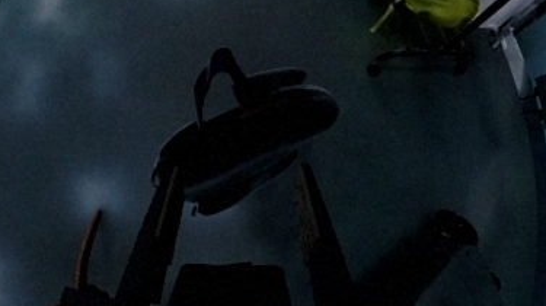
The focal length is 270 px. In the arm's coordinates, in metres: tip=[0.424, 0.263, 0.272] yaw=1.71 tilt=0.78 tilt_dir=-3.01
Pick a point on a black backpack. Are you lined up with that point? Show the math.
Black backpack: pixel (262, 146)
Going straight down, the gripper lands at: (241, 187)
Offset right in the image ≈ 0.024 m
Offset up in the image ≈ 0.044 m
Image right, in the arm's axes = (cos(yaw), sin(yaw)) = (cos(1.71), sin(1.71)) = (-0.139, 0.990)
Image up, in the arm's axes = (-sin(yaw), cos(yaw)) = (-0.990, -0.139)
Move = offset right × image right + offset up × image up = 0.024 × (-0.139, 0.990) + 0.044 × (-0.990, -0.139) = (-0.047, 0.018) m
Target = tip + move = (0.424, 0.263) + (-0.047, 0.018) = (0.377, 0.281) m
Length of the move = √((-0.047)² + 0.018²) = 0.050 m
Lined up (within 0.02 m)? 0.050 ≥ 0.02, so no
